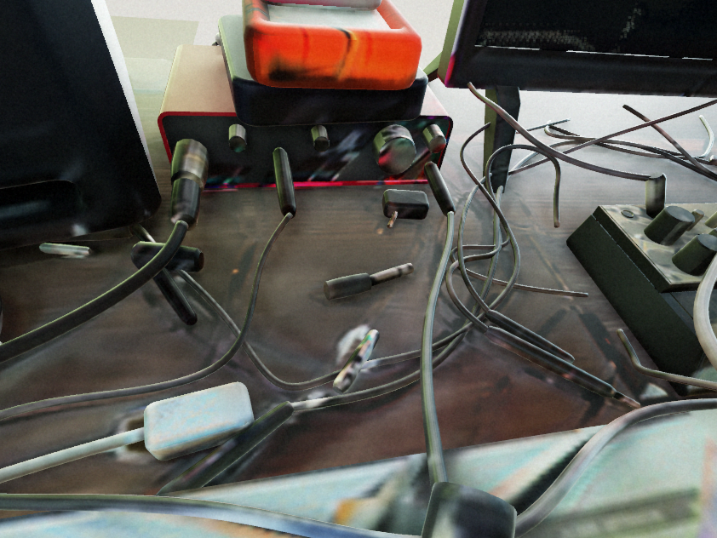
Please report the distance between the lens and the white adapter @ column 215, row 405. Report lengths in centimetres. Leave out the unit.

12.4

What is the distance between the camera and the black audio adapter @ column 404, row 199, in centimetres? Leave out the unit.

23.3

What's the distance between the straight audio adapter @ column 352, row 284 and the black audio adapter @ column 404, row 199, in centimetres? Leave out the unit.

7.7

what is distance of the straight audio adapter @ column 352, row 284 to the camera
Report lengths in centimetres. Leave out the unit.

18.1

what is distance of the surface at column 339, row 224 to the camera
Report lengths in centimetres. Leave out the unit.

22.9

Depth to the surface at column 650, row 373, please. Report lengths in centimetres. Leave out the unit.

15.4

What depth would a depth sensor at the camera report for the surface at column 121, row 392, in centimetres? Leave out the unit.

12.8

